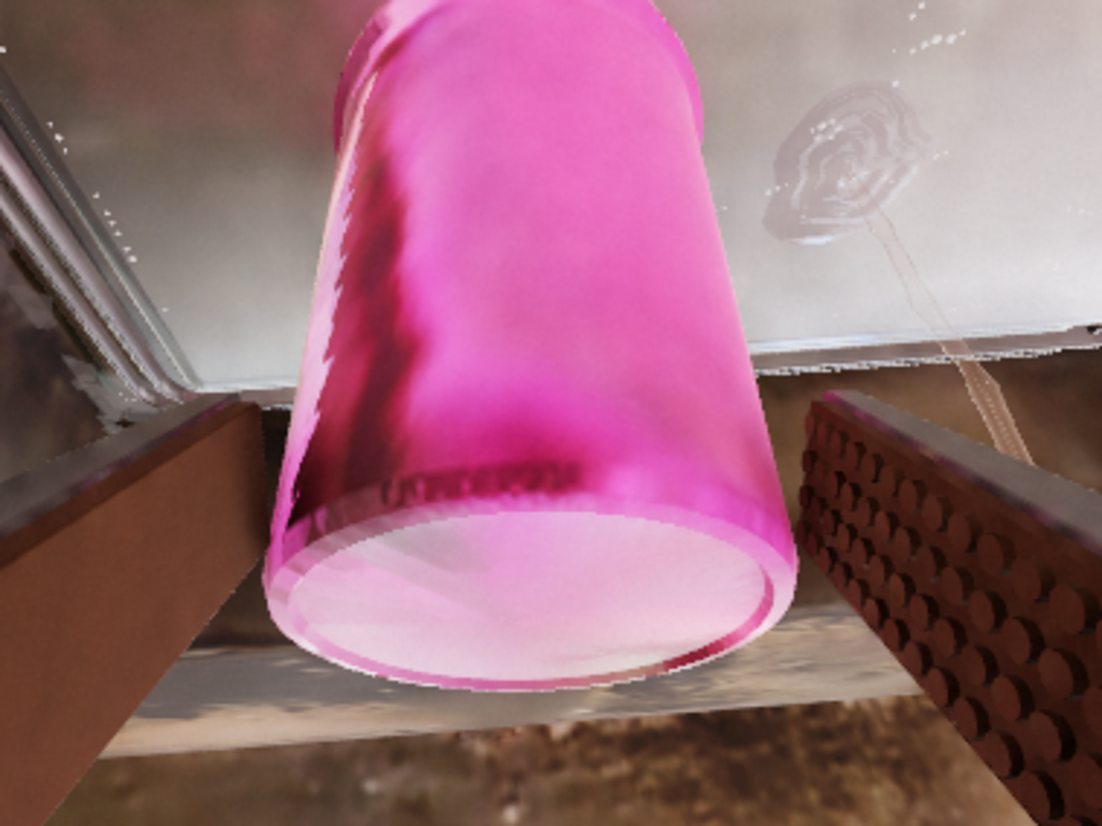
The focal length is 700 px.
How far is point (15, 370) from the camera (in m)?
0.270
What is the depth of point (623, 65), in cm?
13.4
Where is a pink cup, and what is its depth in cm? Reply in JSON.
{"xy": [507, 399], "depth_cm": 8.2}
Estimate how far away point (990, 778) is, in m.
0.365
